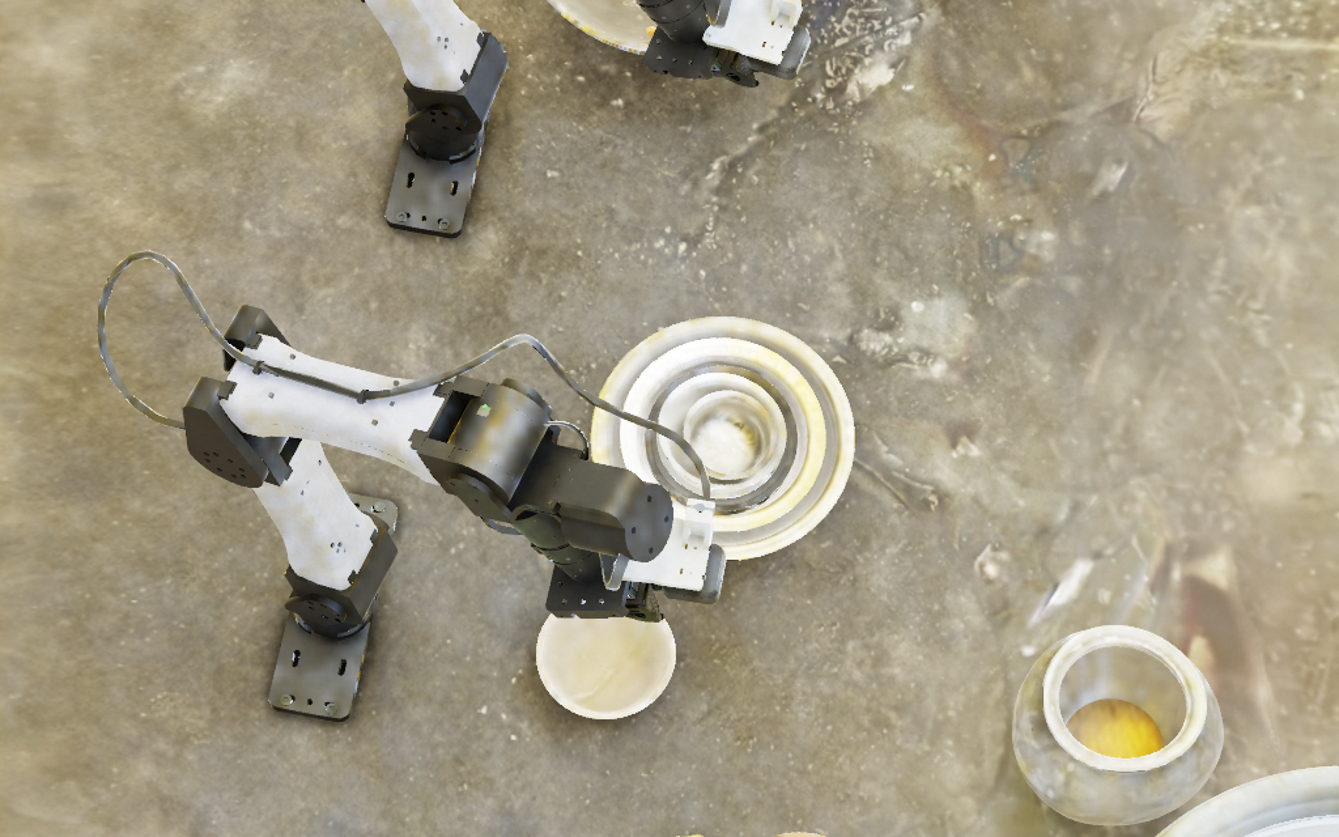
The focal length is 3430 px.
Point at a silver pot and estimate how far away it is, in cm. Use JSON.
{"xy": [1123, 735], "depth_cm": 287.6}
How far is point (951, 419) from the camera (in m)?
2.99
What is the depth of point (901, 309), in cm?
303.2
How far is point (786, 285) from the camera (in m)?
3.04
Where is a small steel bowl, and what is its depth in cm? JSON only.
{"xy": [725, 433], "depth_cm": 293.9}
